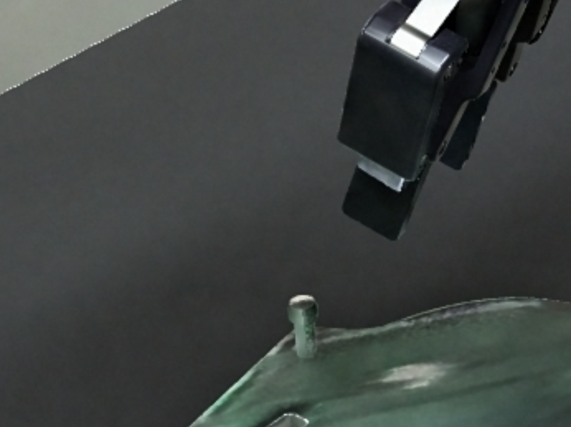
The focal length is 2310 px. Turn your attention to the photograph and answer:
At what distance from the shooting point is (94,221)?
96.0cm

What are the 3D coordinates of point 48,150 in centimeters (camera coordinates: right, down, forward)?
(-10.4, -2.7, 101.4)

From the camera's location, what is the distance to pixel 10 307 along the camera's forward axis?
91.1cm

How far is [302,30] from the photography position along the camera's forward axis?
109.1 centimetres

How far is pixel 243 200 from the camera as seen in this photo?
3.167 feet

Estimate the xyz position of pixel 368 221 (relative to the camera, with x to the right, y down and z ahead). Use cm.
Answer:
(2.7, 0.3, 75.7)

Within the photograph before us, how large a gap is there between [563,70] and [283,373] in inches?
10.91

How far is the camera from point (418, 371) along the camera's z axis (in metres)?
0.817

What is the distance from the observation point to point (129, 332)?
890 mm

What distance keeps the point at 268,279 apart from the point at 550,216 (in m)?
0.119

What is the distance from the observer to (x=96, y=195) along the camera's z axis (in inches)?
38.52

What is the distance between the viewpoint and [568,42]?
1.060m

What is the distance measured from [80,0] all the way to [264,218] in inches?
21.22

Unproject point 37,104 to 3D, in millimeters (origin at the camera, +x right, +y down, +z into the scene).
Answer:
(-112, -49, 1050)

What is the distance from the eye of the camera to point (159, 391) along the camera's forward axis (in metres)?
0.855

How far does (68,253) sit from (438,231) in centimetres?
15.1

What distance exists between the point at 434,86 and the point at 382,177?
0.070 m

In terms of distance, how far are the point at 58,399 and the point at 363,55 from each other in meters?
0.242
